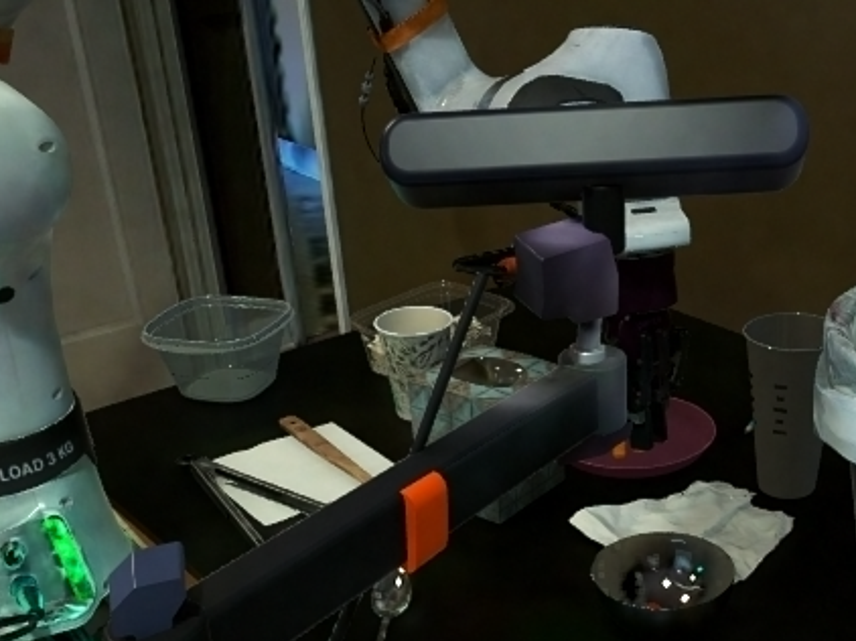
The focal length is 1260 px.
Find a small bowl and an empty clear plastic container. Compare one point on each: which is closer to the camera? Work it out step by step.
Small bowl: pixel (694, 558), depth ≈ 112.3 cm
Empty clear plastic container: pixel (218, 331), depth ≈ 160.1 cm
Compare the depths: 112.3 < 160.1
Closer to the camera: small bowl
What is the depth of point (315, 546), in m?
0.42
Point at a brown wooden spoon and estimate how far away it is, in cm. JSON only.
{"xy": [343, 463], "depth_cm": 135.5}
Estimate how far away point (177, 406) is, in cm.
151.3
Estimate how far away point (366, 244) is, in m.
2.37
